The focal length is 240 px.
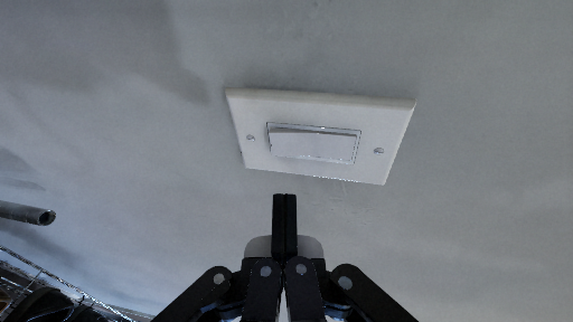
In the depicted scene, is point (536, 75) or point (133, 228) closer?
point (536, 75)

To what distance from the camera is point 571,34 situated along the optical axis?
0.364 ft

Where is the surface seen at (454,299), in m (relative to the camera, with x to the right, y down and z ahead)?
(0.245, 0.201, 0.351)

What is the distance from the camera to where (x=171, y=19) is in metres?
0.143

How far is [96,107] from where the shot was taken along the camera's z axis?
210mm

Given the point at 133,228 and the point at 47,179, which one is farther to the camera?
the point at 133,228

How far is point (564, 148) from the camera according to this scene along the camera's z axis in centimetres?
15.1

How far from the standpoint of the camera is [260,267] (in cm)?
10.0

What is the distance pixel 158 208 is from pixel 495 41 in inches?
14.76

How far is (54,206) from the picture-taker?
1.346 ft

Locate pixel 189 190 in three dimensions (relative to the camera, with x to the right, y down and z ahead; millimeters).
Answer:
(-113, 35, 281)

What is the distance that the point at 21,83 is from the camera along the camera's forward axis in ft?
0.680

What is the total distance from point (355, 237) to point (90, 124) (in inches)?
11.81

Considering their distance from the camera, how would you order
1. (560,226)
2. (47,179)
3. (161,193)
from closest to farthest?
(560,226), (161,193), (47,179)

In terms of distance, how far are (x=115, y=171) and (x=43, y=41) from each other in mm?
150

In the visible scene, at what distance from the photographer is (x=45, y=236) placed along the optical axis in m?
0.559

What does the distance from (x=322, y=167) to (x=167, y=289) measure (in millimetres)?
730
